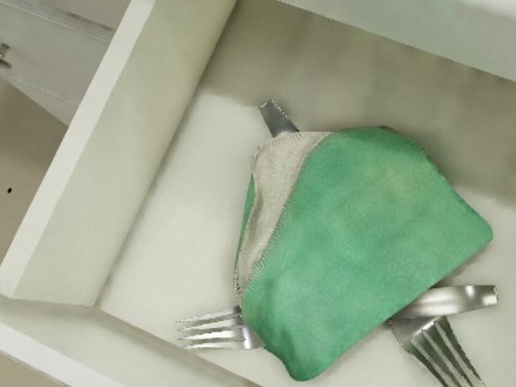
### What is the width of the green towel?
~0.139 m

